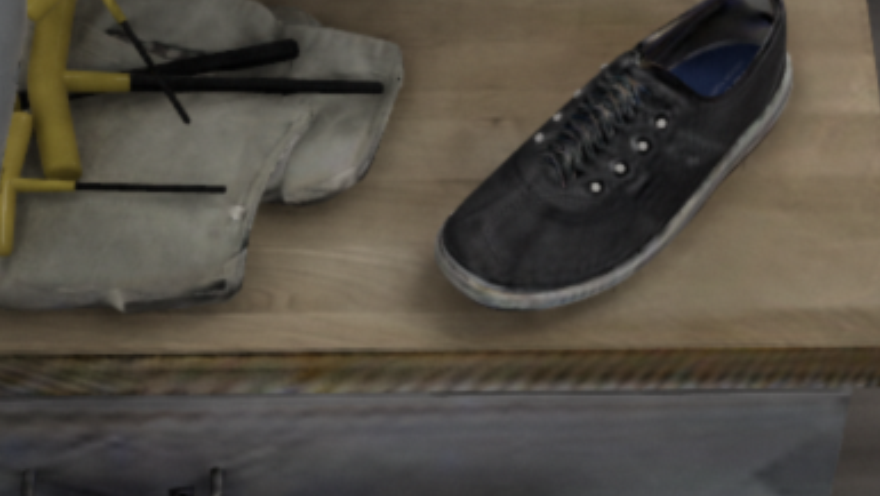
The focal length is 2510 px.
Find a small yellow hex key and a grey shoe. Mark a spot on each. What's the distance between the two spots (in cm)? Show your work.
Small yellow hex key: at (12, 161), depth ≈ 128.2 cm
Grey shoe: at (609, 138), depth ≈ 126.8 cm
Offset in the image plane ≈ 30.4 cm
Depth offset = 128.2 − 126.8 = 1.4 cm
Total distance = √(offset in the image plane² + depth offset²) = √(30.4² + 1.4²) = 30.4 cm
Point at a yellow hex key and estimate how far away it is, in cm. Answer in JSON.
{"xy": [46, 56], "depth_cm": 131.9}
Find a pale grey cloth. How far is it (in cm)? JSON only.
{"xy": [307, 168], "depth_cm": 130.8}
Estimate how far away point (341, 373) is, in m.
1.28
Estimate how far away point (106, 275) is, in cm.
126.3
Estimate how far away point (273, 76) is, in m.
1.36
